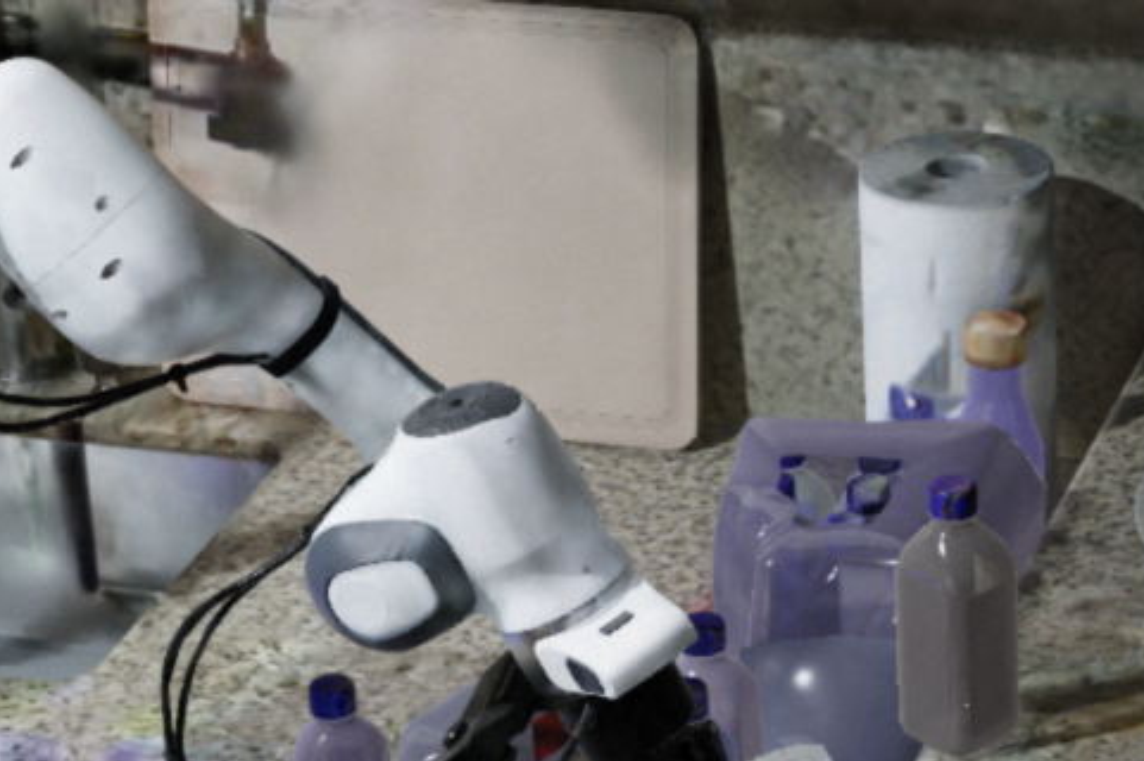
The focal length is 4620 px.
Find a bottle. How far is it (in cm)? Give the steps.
Position in the image: (954, 588)
Edges: (954, 521), (959, 756)
Size in pixels = √((959 - 954)² + (756 - 521)²) = 235 px
Physical size ≈ 15.6 cm
Depth = focal length × physical size / size in pixels = 4620 × 15.6 / 235 = 306.7 cm
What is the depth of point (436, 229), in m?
3.636
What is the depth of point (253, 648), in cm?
338.2
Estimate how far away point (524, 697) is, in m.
2.698
